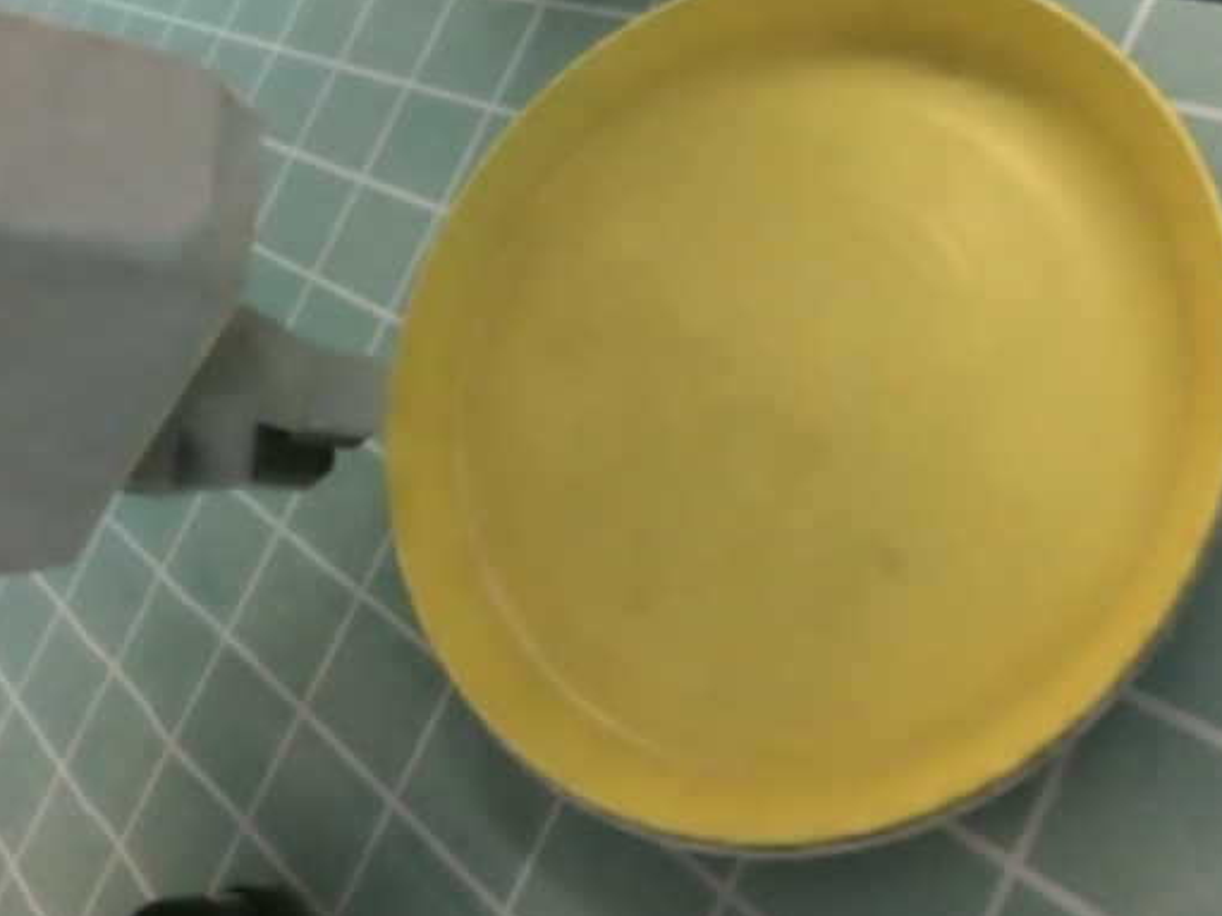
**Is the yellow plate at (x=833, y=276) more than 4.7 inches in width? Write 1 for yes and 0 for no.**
1

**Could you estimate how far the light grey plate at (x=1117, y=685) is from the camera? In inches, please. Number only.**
6.7

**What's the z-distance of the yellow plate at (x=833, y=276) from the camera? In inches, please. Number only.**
9.2

